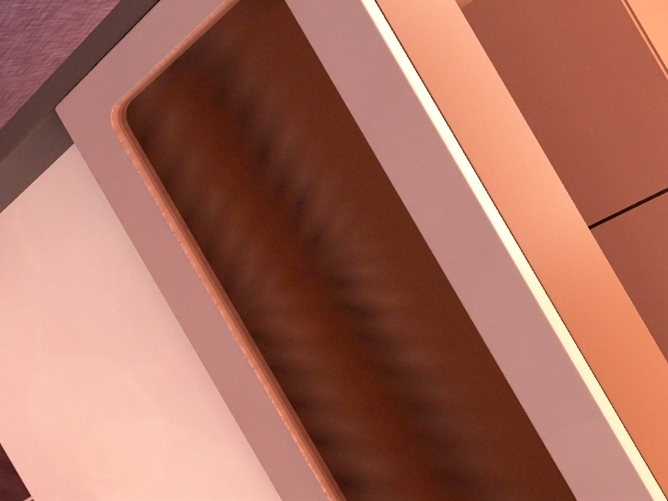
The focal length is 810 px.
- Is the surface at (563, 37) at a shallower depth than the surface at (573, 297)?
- No.
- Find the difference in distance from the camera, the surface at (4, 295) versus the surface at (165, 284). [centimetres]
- 13.3 cm.
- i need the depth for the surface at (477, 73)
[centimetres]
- 31.1 cm.
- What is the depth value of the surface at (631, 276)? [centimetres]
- 135.5 cm.
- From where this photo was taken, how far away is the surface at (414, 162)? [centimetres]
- 27.1 cm.
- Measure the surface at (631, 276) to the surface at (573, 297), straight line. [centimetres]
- 114.7 cm.
